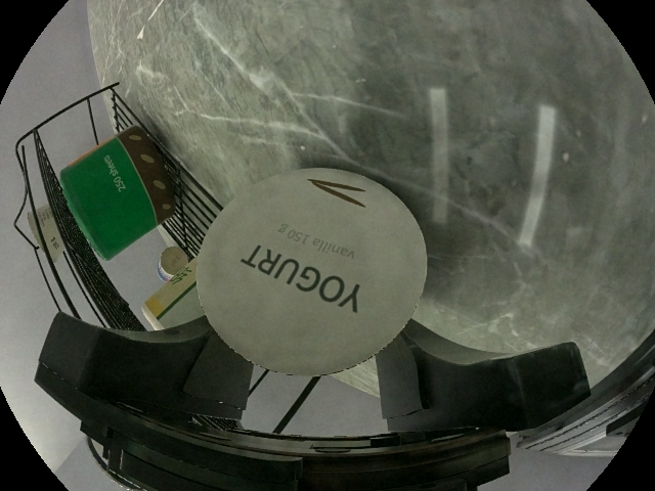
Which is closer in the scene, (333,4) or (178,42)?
(333,4)

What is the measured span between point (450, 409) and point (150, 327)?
0.644 m

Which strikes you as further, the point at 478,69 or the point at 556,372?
the point at 478,69

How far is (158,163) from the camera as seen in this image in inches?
7.64

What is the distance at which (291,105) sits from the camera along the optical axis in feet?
0.371

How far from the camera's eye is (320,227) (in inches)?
3.99

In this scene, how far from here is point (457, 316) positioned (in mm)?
137

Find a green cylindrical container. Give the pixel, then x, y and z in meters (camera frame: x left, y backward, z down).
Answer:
(115, 174), at (0.198, -0.162, -0.066)

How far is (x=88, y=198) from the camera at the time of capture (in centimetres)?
14.4

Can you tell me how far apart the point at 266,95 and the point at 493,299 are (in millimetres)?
170

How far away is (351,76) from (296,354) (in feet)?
0.364

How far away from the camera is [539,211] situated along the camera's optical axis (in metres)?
0.076

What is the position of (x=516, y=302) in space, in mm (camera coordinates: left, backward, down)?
(-105, -106, 31)

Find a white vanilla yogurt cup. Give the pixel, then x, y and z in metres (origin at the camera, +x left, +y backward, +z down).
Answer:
(302, 262), at (0.010, -0.093, 0.006)

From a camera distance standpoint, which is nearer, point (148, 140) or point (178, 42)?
point (178, 42)

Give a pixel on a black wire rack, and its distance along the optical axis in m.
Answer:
(83, 259), 0.141 m

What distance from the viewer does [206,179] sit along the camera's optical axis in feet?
0.668

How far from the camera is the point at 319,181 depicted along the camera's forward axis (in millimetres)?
116

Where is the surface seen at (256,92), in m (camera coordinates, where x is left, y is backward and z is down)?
(0.041, -0.118, -0.087)
